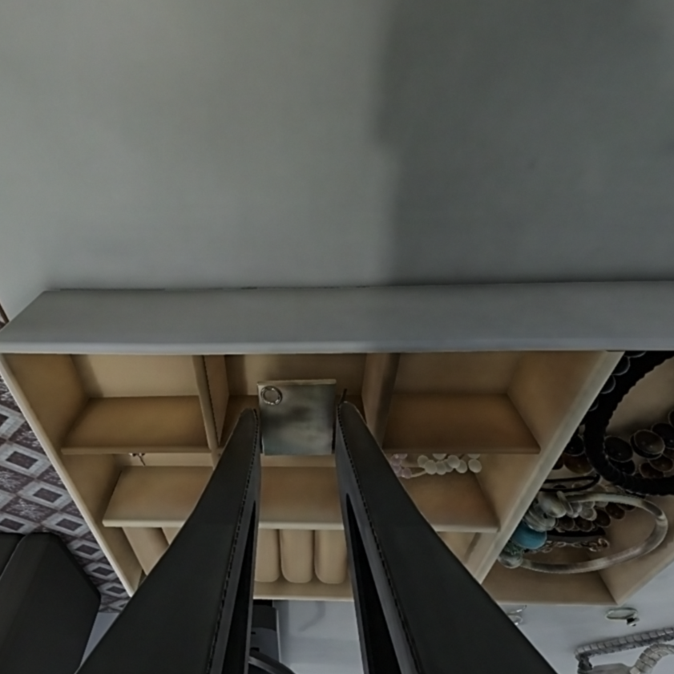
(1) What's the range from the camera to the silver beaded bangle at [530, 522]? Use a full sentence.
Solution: The silver beaded bangle at [530, 522] lies at roughly 160 mm from the camera.
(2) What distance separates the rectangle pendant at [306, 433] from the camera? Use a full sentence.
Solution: In this image, the depth of the rectangle pendant at [306, 433] is roughly 103 mm.
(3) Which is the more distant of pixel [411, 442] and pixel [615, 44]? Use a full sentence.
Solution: Of pixel [411, 442] and pixel [615, 44], the one with the larger depth is pixel [411, 442].
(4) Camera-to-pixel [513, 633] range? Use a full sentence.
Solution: The image puts pixel [513, 633] at a depth of 54 mm.
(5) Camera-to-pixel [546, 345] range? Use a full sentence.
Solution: The range from the camera to pixel [546, 345] is 92 mm.
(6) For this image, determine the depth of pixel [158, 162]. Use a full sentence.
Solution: The depth of pixel [158, 162] is 74 mm.
